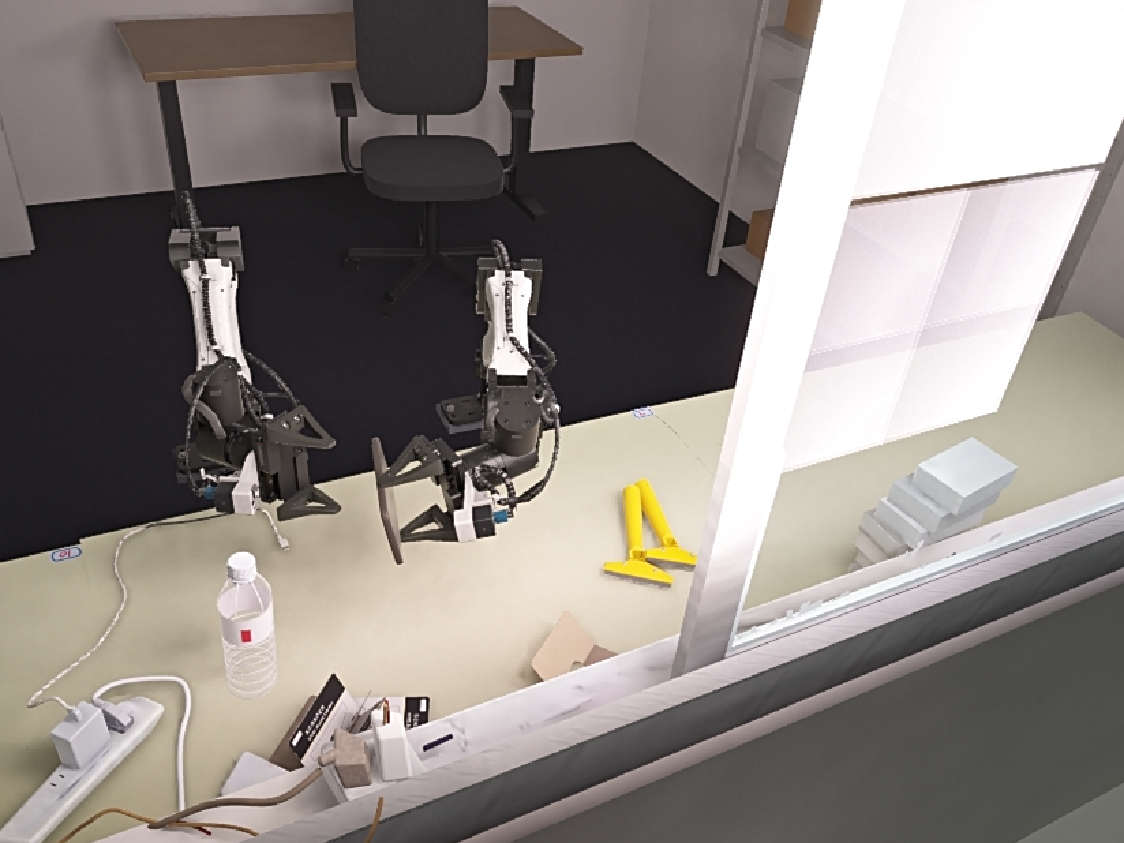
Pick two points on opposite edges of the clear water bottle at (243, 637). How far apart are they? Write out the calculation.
True size ≈ 6.3 cm
Endpoints: (222, 639), (275, 634)
Apparent size = √((275 − 222)² + (639 − 634)²) = 53 px
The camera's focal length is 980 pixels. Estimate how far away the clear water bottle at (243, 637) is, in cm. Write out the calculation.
Distance = focal length × true size ÷ apparent size = 980 × 6.3 ÷ 53 = 116.5 cm
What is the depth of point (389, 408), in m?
3.07
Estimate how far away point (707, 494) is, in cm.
169.8
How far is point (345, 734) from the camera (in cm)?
100.2
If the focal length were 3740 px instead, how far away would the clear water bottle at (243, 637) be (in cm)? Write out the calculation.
Distance = focal length × true size ÷ apparent size = 3740 × 6.3 ÷ 53 = 444.6 cm
